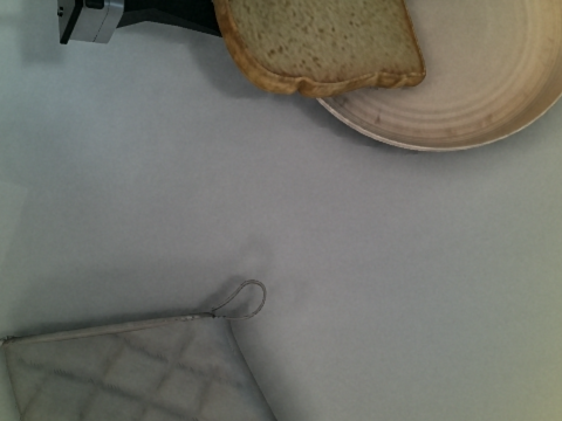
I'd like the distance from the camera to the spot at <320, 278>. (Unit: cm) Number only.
54.0
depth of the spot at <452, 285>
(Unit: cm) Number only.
54.3
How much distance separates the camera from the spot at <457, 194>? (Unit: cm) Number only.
55.8
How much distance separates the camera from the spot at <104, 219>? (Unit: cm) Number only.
54.4
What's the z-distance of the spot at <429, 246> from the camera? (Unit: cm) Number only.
54.9
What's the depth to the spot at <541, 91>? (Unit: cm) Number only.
55.9
